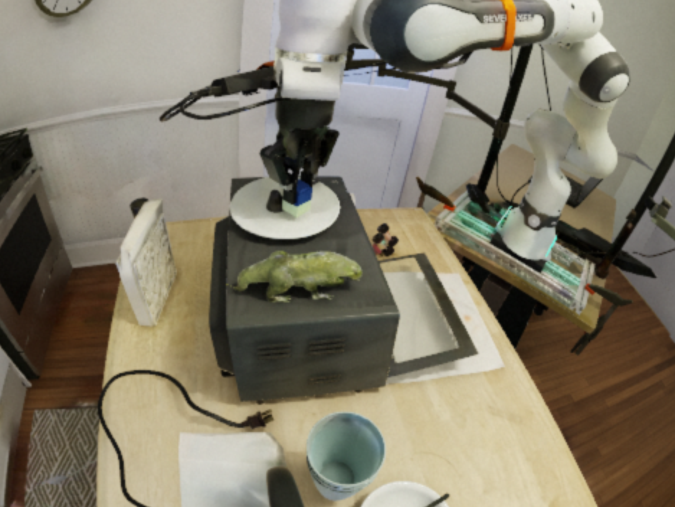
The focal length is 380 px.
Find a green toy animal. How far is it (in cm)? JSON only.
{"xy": [272, 271], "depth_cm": 42.5}
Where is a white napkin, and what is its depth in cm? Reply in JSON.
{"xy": [235, 473], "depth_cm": 49.0}
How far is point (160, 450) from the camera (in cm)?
49.1
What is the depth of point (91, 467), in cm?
115.2
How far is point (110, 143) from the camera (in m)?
1.46
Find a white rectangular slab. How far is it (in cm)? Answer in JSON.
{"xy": [148, 267], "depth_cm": 59.2}
